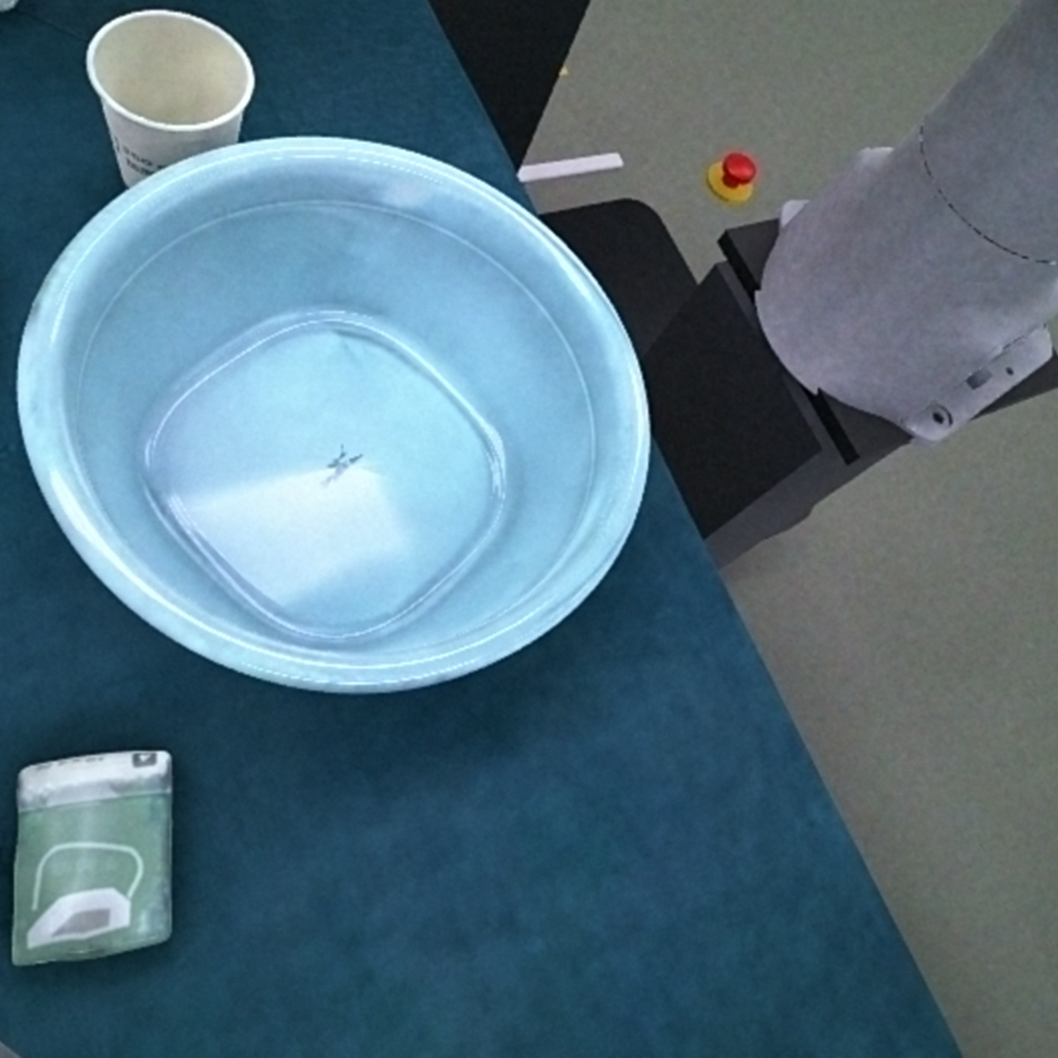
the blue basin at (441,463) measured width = 253 mm
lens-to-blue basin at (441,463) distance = 494 mm
